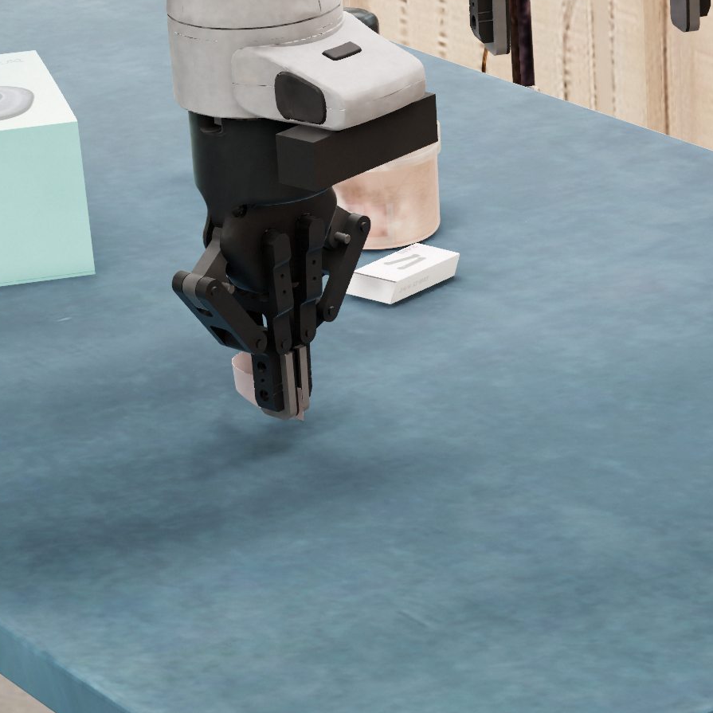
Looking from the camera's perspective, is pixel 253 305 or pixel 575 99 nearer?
pixel 253 305

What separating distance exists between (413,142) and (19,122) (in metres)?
0.393

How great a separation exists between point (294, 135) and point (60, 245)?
0.410 meters

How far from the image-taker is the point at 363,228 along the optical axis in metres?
1.730

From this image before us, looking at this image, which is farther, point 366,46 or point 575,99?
point 575,99

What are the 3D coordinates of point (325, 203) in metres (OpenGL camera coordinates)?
(-0.016, 0.079, -1.707)

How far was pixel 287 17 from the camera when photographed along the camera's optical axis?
1.613 metres

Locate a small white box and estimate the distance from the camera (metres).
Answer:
(370, 284), 1.922 metres

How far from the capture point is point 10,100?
2.004 meters

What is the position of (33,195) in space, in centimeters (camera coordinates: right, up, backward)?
(-19.3, 9.6, -196.9)

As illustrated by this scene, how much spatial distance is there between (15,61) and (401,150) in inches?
20.08

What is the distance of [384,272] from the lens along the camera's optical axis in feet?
6.309

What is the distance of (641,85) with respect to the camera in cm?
296.2

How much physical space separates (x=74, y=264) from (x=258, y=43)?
406mm

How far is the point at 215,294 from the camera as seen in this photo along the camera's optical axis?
1.655 m

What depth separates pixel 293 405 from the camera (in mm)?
1721

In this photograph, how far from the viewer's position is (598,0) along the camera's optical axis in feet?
9.757
